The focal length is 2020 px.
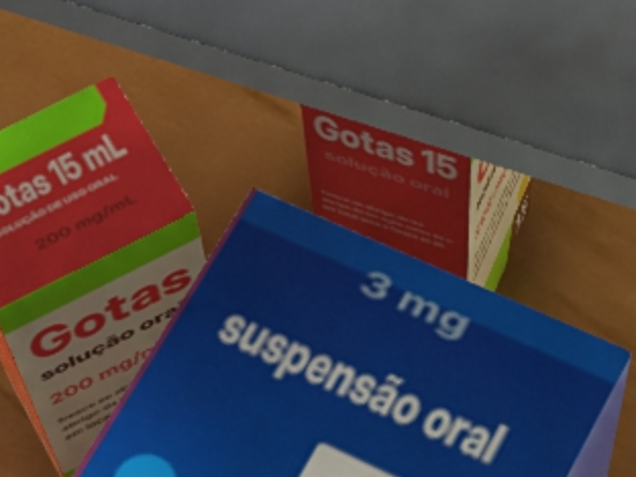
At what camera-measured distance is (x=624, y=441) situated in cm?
42.1

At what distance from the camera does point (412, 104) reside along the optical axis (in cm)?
14.6

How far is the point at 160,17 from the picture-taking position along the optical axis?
0.494ft

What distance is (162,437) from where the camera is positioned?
0.846 ft

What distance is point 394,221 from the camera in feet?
1.284

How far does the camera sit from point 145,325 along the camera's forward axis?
374mm

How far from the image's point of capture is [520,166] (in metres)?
0.144

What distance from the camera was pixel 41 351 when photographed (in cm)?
36.2

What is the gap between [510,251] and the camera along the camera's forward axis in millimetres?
441
